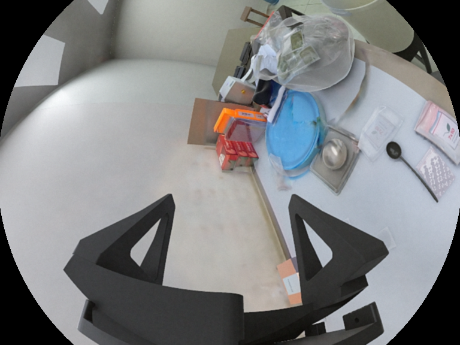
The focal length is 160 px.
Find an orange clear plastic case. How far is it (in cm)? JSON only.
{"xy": [232, 120], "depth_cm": 71.8}
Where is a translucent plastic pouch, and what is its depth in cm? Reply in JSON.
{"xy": [373, 130], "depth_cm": 28.3}
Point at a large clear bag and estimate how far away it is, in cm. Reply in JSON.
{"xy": [316, 62], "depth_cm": 27.1}
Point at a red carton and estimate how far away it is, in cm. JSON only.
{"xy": [240, 150], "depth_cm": 83.5}
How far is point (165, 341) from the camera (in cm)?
2.2
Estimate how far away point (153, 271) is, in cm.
8.2
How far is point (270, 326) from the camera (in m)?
0.053
